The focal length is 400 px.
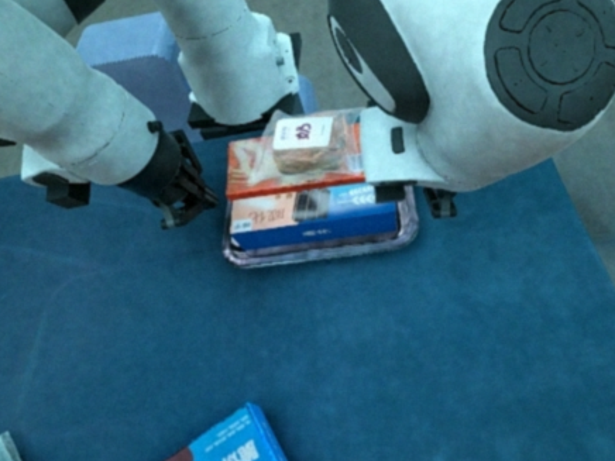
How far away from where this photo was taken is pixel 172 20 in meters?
0.536

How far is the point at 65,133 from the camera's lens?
329mm

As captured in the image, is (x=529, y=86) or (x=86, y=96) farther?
(x=86, y=96)

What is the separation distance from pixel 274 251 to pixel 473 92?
37.7 cm

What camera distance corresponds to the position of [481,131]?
0.654 feet

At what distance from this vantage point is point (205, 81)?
2.003 ft

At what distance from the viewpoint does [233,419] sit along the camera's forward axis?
39.4 centimetres

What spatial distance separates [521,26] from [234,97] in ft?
1.671

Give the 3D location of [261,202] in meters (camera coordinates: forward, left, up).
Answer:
(0.516, 0.056, 0.036)

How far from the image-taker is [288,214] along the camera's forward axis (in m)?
0.496

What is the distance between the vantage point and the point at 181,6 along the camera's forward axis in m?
0.512

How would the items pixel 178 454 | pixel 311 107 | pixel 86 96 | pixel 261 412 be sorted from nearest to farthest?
pixel 86 96
pixel 178 454
pixel 261 412
pixel 311 107

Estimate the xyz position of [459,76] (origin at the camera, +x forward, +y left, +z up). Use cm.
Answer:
(19.1, -7.4, 7.6)

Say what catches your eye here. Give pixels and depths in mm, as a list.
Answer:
- metal tray (239, 257): 518 mm

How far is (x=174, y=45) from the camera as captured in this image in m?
0.813

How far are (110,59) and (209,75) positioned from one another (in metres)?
0.307

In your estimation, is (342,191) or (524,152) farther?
(342,191)

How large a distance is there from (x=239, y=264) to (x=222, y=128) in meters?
0.270
